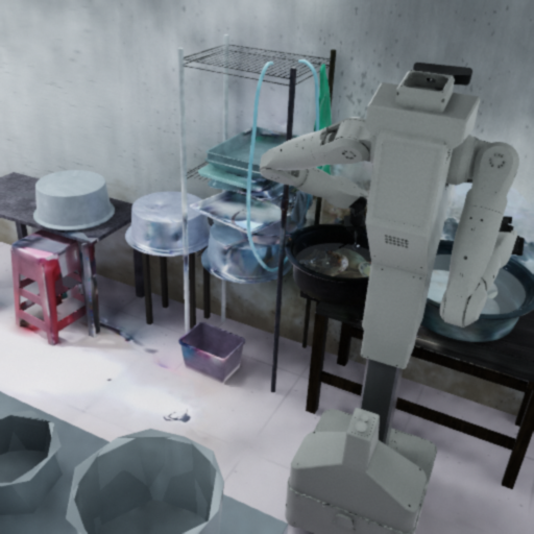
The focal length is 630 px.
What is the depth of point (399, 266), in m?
2.00
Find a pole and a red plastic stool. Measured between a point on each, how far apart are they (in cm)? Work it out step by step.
Pole: pixel (273, 382), depth ≈ 316.7 cm
Red plastic stool: pixel (42, 255), depth ≈ 326.5 cm
Offset in the image plane ≈ 136.8 cm
Depth offset = 326.5 - 316.7 = 9.8 cm
Distance = sqrt(offset in the image plane^2 + depth offset^2) = sqrt(136.8^2 + 9.8^2) = 137.2 cm
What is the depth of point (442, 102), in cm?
160.5
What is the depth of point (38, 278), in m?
3.31
